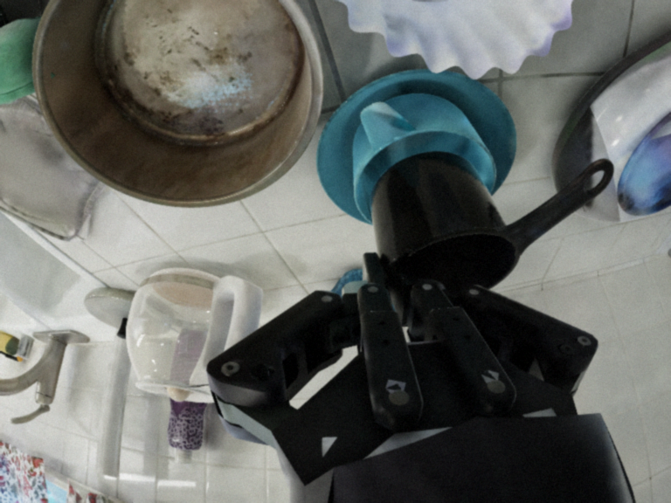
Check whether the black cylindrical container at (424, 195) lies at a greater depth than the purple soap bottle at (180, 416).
No

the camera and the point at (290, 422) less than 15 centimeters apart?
Yes

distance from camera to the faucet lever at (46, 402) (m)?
0.513 meters

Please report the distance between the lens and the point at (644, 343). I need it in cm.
34.6 centimeters

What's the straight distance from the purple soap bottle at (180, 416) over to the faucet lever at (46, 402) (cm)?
44.7 centimeters

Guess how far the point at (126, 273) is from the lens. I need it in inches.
15.0 inches

